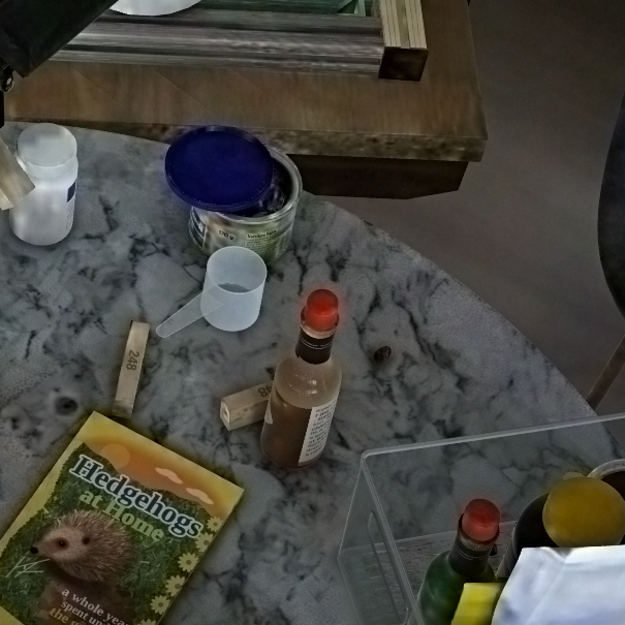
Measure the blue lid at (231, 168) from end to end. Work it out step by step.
True size ≈ 8.7 cm
Edge pixels: (164, 168), (273, 168)
Size in the image = 273 - 164 = 109 px
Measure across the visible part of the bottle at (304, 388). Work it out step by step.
True size ≈ 4.7 cm
Edge pixels: (273, 381), (337, 397)
Size in the image = √((337 - 273)² + (397 - 381)²) = 66 px
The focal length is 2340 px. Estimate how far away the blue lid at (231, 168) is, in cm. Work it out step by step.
Distance = focal length × true size / size in the image = 2340 × 8.7 / 109 = 186.8 cm
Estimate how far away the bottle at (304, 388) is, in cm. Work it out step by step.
Distance = focal length × true size / size in the image = 2340 × 4.7 / 66 = 166.6 cm
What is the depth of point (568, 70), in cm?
307.5
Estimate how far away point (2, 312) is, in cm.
182.3
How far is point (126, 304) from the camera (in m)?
1.837
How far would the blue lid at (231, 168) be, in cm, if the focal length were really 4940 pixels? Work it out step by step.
Distance = focal length × true size / size in the image = 4940 × 8.7 / 109 = 394.3 cm
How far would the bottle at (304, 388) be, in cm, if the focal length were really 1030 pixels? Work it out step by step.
Distance = focal length × true size / size in the image = 1030 × 4.7 / 66 = 73.3 cm
